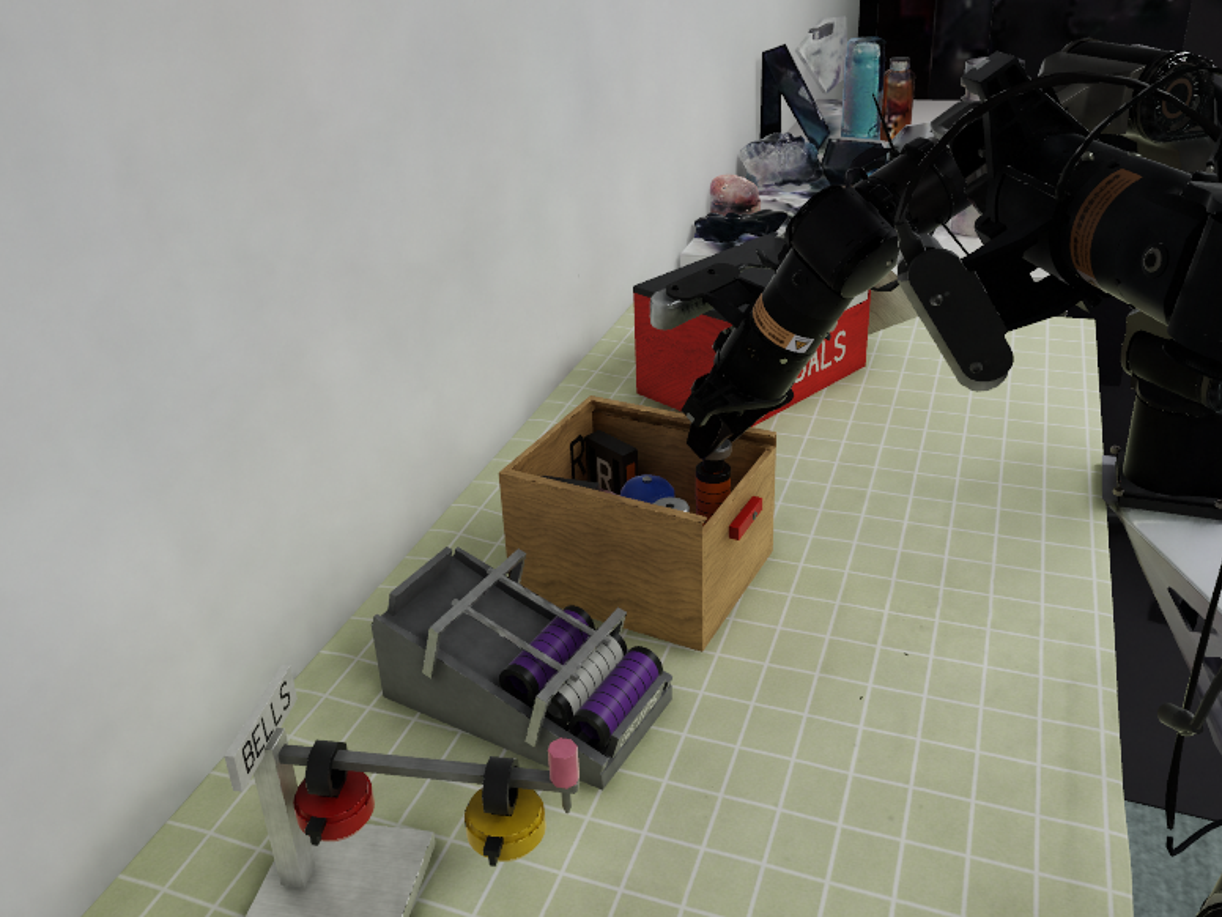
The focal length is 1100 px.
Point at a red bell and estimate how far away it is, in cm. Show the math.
Position in the image: (331, 810)
Edge pixels: (320, 740), (342, 839)
Apparent size = sqrt((342 - 320)^2 + (839 - 740)^2) = 101 px
Real size ≈ 5.8 cm
Distance = focal length * real size / apparent size = 1100 * 5.8 / 101 = 63.2 cm
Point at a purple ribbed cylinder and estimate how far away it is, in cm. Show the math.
Position in the image: (611, 709)
Edge pixels: (581, 740), (651, 650)
Apparent size = sqrt((651 - 581)^2 + (740 - 650)^2) = 114 px
Real size ≈ 8.6 cm
Distance = focal length * real size / apparent size = 1100 * 8.6 / 114 = 83.0 cm
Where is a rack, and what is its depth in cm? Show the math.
Position in the image: (436, 653)
Edge pixels: (487, 740), (547, 600)
Apparent size = sqrt((547 - 487)^2 + (740 - 600)^2) = 152 px
Real size ≈ 10.9 cm
Distance = focal length * real size / apparent size = 1100 * 10.9 / 152 = 78.9 cm
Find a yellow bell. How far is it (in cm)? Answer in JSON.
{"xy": [518, 829], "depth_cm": 61.3}
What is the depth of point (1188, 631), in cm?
97.5
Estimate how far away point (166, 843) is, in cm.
73.6
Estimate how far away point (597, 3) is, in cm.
130.2
